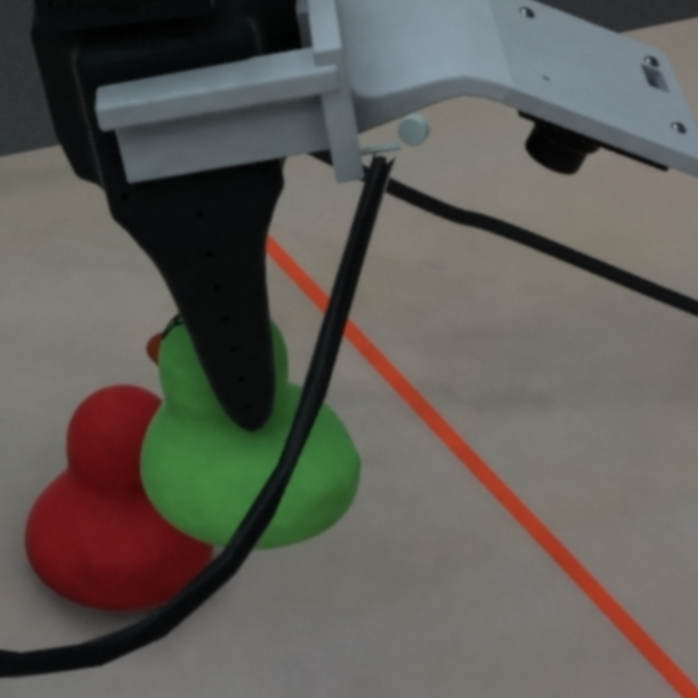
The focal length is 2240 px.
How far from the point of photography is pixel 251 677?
0.518 metres

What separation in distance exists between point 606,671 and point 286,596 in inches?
3.09

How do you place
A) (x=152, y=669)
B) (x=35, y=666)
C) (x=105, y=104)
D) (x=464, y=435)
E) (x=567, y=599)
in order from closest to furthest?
(x=35, y=666) → (x=105, y=104) → (x=152, y=669) → (x=567, y=599) → (x=464, y=435)

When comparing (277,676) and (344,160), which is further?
(277,676)

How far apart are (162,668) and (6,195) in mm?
209

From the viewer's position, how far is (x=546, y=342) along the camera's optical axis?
2.102 ft

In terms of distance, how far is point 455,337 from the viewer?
0.639 metres

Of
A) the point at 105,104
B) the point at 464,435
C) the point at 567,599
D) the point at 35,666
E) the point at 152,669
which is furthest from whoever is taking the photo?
the point at 464,435

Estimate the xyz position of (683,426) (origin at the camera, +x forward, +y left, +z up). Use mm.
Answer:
(614, -91, -21)

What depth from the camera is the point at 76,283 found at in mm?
643

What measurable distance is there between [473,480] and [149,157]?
21.6 centimetres

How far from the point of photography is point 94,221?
0.671m

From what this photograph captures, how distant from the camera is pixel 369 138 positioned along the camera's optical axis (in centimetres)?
72.6

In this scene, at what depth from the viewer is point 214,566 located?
33.0 cm

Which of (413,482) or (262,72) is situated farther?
(413,482)

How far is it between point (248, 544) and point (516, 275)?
1.131 feet

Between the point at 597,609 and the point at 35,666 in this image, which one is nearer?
the point at 35,666

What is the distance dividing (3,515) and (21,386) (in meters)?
0.054

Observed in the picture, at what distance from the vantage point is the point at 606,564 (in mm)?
563

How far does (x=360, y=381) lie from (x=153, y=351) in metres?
0.152

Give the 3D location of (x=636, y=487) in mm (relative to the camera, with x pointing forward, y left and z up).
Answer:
(590, -75, -36)

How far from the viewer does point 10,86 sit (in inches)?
87.69

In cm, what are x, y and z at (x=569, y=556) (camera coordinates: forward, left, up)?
(56.4, -5.5, -5.2)
